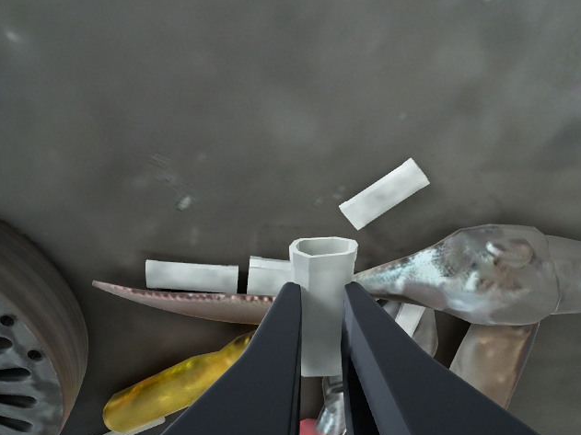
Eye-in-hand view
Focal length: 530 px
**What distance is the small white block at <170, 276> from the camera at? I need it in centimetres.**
The distance from the camera to the small white block at <170, 276> is 18.7 cm.

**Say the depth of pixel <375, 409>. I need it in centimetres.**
Seen from the camera, pixel <375, 409> lies at a depth of 7.2 cm.

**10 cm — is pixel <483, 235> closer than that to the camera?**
nope

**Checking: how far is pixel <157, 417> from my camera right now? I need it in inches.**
The estimated depth of pixel <157, 417> from the camera is 8.1 in.

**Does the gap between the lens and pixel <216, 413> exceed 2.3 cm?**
yep

